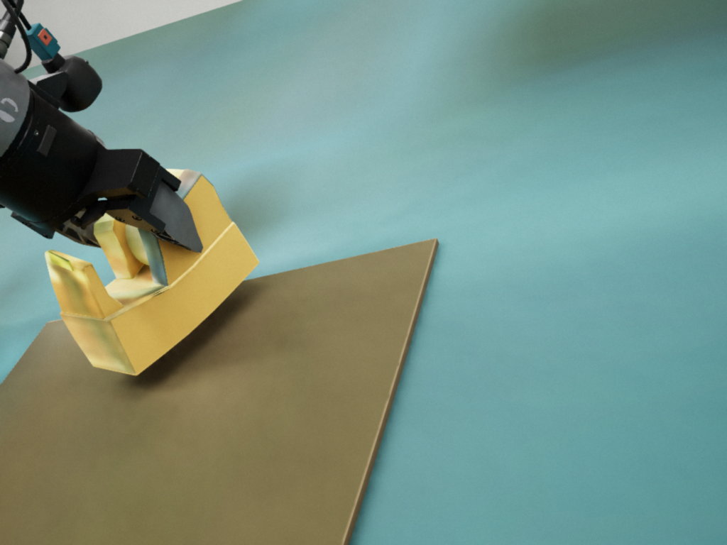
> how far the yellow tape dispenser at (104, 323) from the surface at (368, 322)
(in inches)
Approximately 6.5 inches
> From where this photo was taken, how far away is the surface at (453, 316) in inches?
Approximately 26.7 inches
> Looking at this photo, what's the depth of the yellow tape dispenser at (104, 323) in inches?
Approximately 27.3 inches
